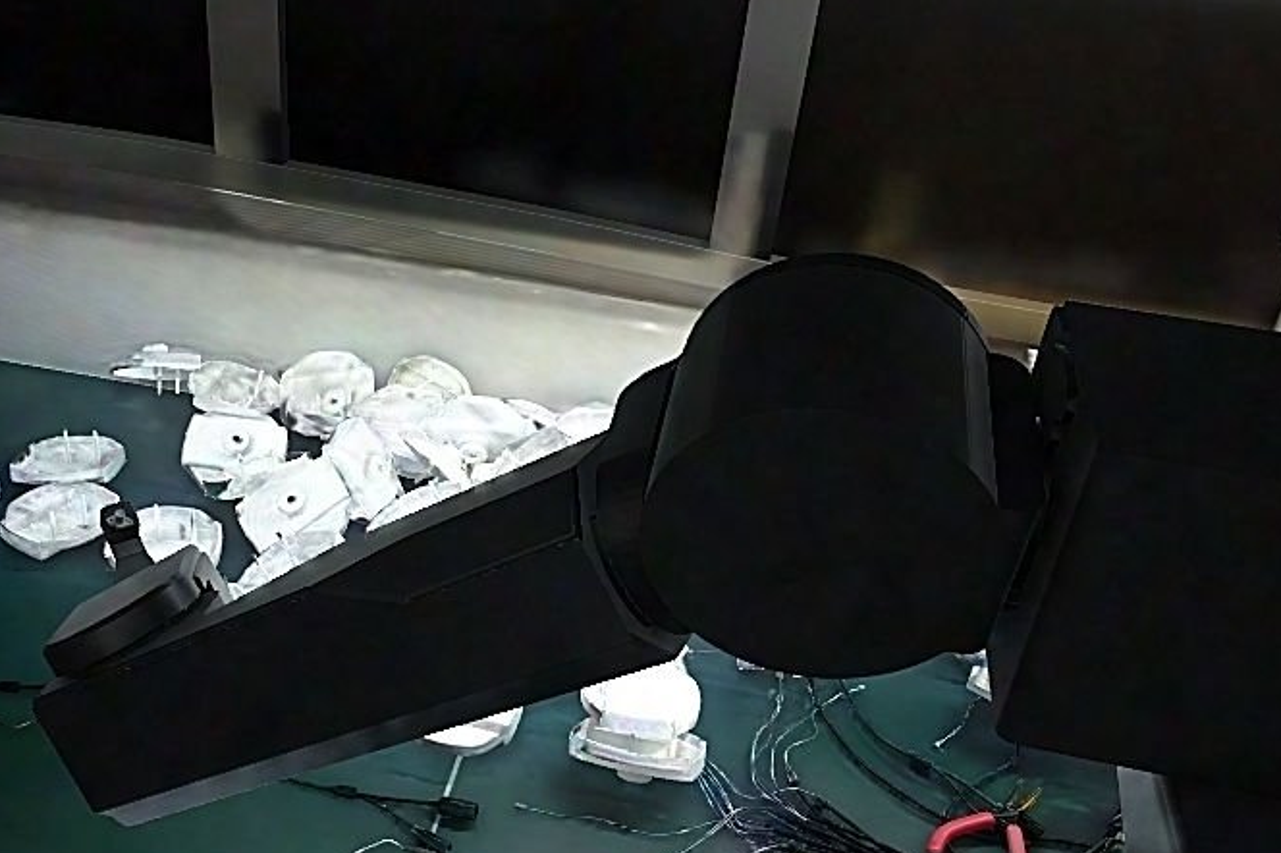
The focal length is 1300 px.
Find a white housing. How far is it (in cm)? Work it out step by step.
Position in the image: (47, 533)
Edge pixels: (1, 536), (117, 494)
Size in the image = √((117 - 1)² + (536 - 494)²) = 123 px
Actual size ≈ 12.1 cm
Distance from the camera = focal length × actual size / size in the image = 1300 × 12.1 / 123 = 127.9 cm
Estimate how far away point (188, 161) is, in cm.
155.4
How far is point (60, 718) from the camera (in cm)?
62.9
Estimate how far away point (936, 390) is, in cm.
41.9
